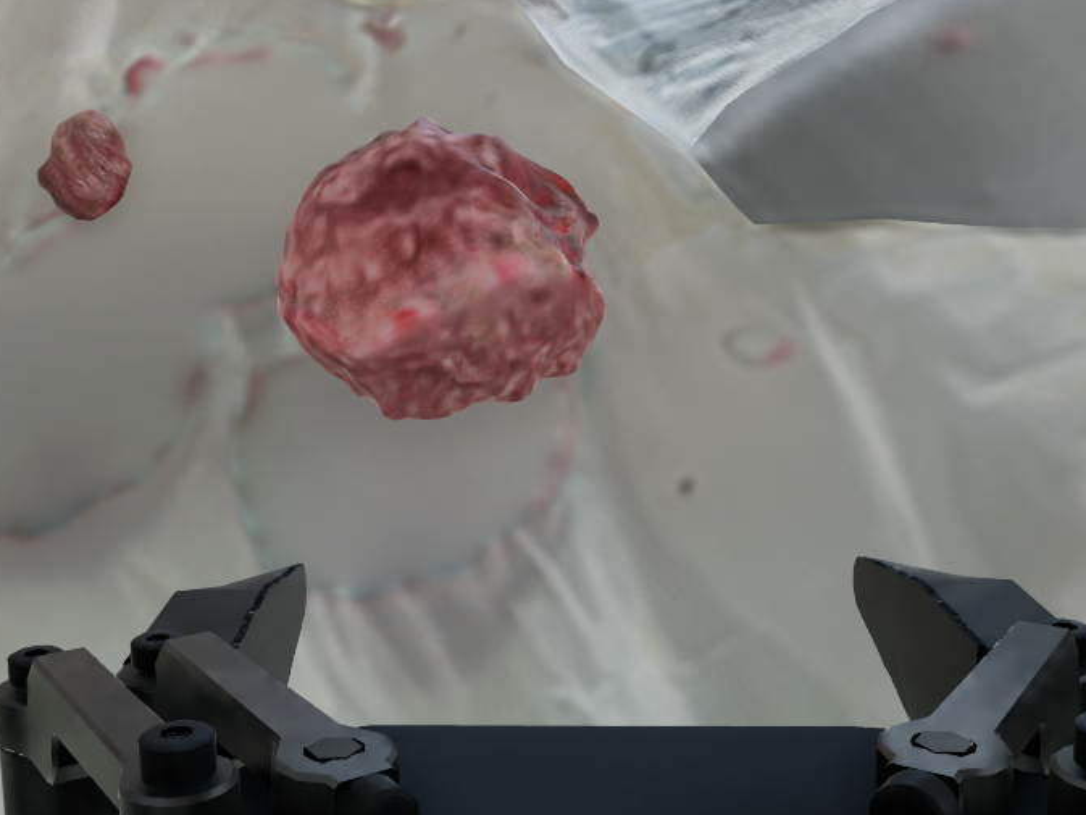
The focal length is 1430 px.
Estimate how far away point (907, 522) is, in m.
0.327
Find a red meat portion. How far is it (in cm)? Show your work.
Location: (468, 254)
Edge pixels: (307, 188), (580, 366)
Size in pixels = √((580 - 307)² + (366 - 188)²) = 326 px
Actual size ≈ 7.9 cm
Distance = focal length · actual size / size in pixels = 1430 · 7.9 / 326 = 34.7 cm
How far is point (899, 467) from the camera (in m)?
0.333
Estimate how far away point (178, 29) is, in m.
0.444
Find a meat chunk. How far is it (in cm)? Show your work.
Location: (75, 158)
Edge pixels: (49, 193), (120, 138)
Size in pixels = √((120 - 49)² + (193 - 138)²) = 90 px
Actual size ≈ 2.6 cm
Distance = focal length · actual size / size in pixels = 1430 · 2.6 / 90 = 41.3 cm
